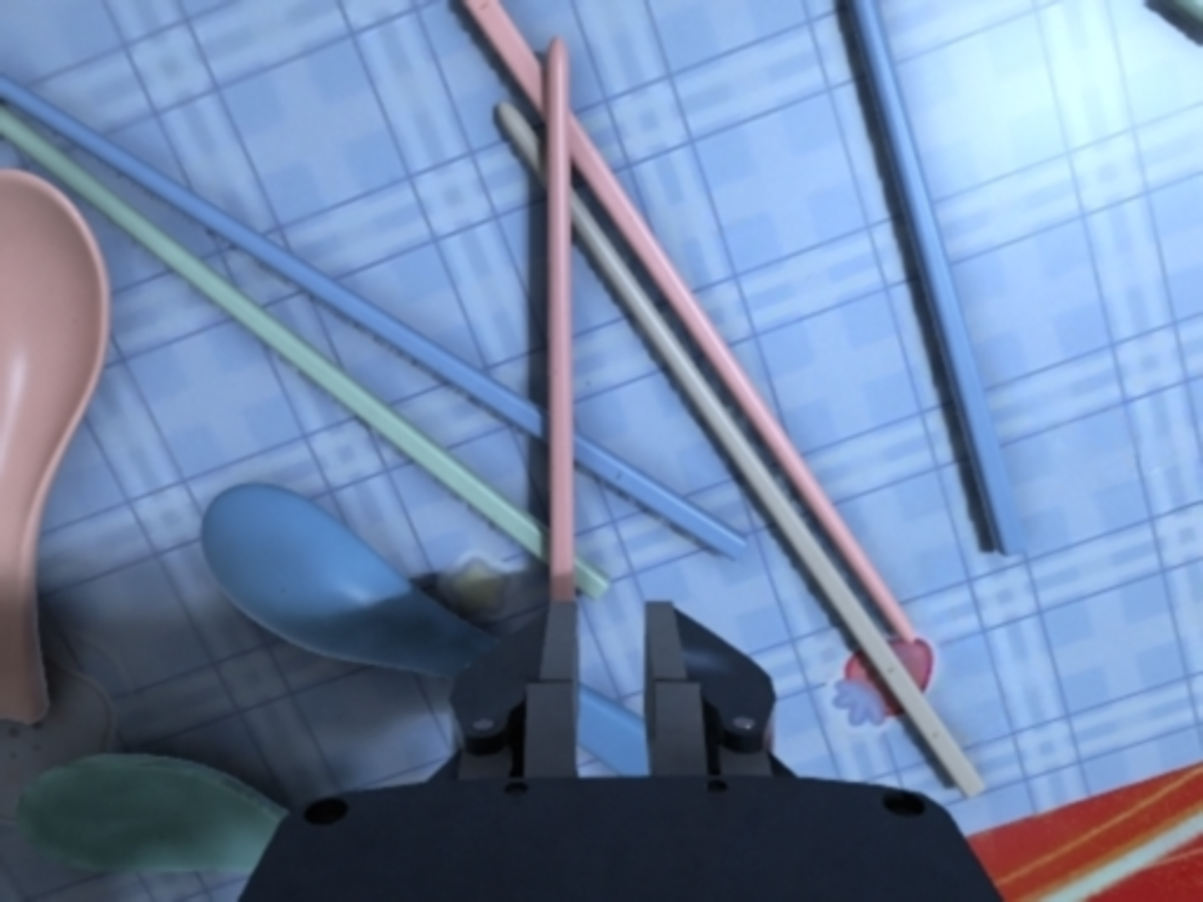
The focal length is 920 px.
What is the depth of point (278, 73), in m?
0.223
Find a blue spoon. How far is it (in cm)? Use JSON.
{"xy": [351, 616], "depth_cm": 23.6}
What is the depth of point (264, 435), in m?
0.246
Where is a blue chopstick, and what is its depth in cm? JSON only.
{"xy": [316, 278], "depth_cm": 23.0}
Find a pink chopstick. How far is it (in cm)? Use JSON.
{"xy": [565, 480], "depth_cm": 23.5}
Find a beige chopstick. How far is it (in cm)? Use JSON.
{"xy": [926, 724], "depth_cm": 26.1}
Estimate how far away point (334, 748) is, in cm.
26.9
